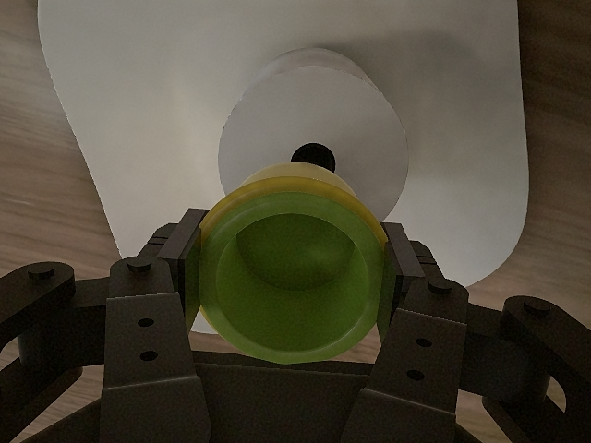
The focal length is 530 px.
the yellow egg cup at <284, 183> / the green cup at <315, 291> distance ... 5.4 centimeters.
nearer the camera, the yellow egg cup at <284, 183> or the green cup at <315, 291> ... The yellow egg cup.
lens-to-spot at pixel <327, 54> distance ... 22.7 centimeters.
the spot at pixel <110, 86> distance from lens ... 25.7 centimeters.
